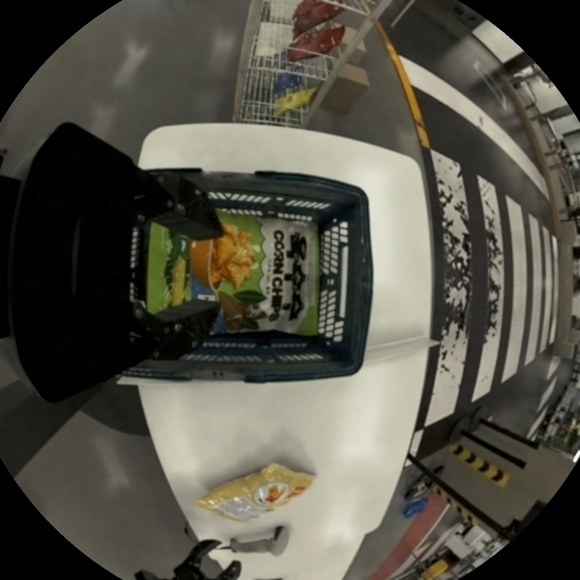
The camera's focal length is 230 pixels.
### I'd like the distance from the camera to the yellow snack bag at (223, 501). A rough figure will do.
31 centimeters

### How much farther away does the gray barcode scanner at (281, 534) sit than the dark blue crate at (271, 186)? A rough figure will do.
14 centimeters

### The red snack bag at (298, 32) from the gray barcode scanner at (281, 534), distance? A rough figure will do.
148 centimeters

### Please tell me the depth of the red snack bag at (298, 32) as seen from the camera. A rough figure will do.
41 centimeters

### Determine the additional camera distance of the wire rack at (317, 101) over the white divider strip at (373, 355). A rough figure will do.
18 centimeters

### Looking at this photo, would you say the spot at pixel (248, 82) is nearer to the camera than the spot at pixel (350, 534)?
no

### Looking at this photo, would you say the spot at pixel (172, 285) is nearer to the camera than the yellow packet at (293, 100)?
yes

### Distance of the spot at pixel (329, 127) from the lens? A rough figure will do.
117 centimeters

